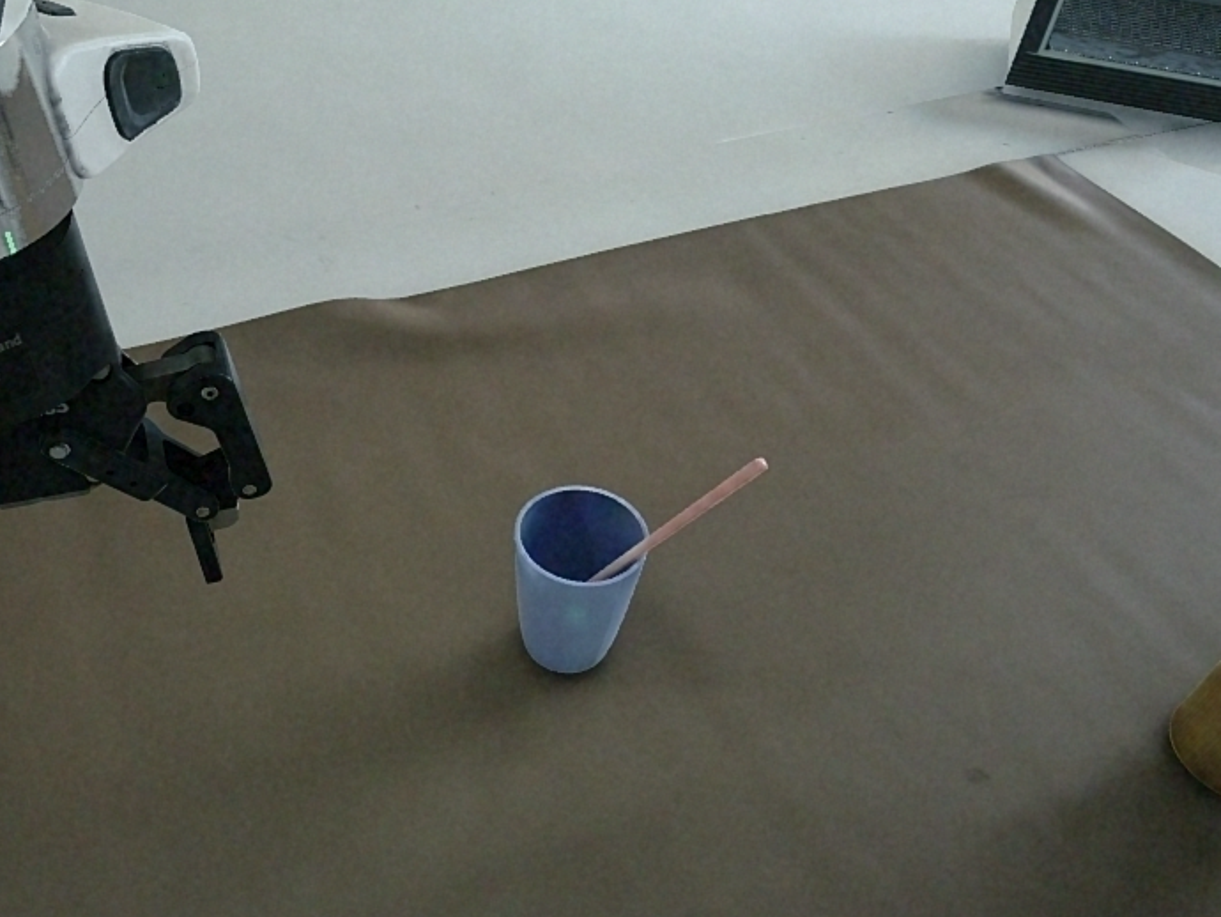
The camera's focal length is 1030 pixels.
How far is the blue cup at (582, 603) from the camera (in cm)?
65.3
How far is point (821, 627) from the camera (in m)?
0.699
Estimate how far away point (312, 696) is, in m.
0.645
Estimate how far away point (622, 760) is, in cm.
62.5
